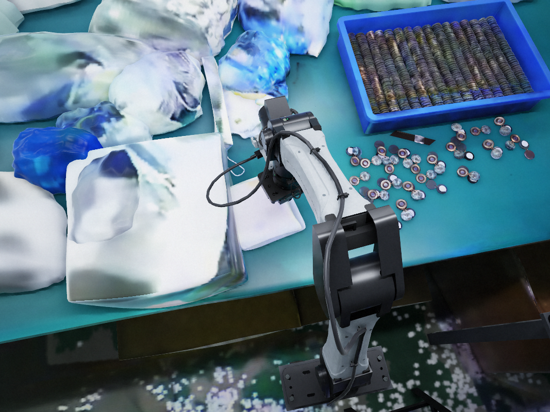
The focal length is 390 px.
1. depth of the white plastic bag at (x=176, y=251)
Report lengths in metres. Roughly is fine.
0.76 m, roughly.
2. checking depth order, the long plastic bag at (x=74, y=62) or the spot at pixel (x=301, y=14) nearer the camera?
Looks like the long plastic bag at (x=74, y=62).
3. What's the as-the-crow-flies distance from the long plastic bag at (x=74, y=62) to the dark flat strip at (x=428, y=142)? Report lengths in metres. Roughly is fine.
Best guess: 0.84 m.
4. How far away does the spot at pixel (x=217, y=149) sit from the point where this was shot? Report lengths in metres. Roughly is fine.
Roughly 0.85 m from the viewpoint.
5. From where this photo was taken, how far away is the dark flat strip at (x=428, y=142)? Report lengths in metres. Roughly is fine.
0.97 m, roughly.
